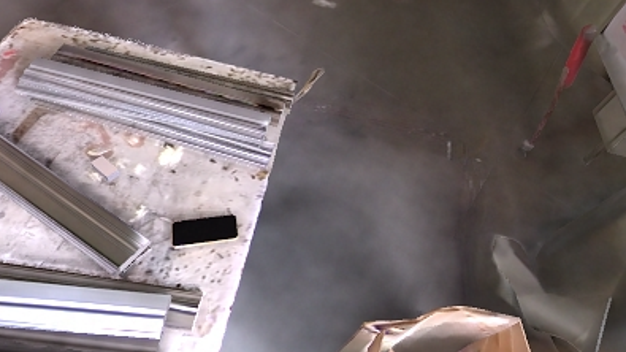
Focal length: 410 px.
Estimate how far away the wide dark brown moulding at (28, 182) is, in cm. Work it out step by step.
True size ~ 8.0 cm
Opposite edges: (19, 196), (41, 164)
Apparent size = sqrt((41 - 19)**2 + (196 - 164)**2) = 39 px
Depth = focal length * true size / apparent size = 410 * 8.0 / 39 = 84.1 cm
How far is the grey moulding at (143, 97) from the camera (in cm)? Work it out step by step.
True size ~ 60.5 cm
Opposite edges: (25, 68), (267, 128)
Apparent size = sqrt((267 - 25)**2 + (128 - 68)**2) = 249 px
Depth = focal length * true size / apparent size = 410 * 60.5 / 249 = 99.6 cm
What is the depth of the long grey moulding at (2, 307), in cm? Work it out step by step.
True size ~ 8.1 cm
Opposite edges: (1, 326), (5, 279)
Apparent size = sqrt((5 - 1)**2 + (326 - 279)**2) = 47 px
Depth = focal length * true size / apparent size = 410 * 8.1 / 47 = 70.7 cm
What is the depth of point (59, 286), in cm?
74.9
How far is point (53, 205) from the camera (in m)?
0.824
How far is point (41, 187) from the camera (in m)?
0.843
